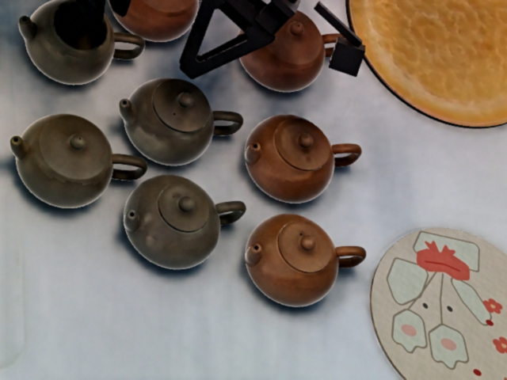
Please work out how wide the dark brown teapot @ <200, 244> is. Report lengths in m.
Answer: 0.08 m
What would you say the width of the dark brown teapot lid @ <190, 206> is? Report lengths in m.
Answer: 0.04 m
the depth at the dark brown teapot lid @ <190, 206>? Report lengths in m.
Answer: 1.70 m
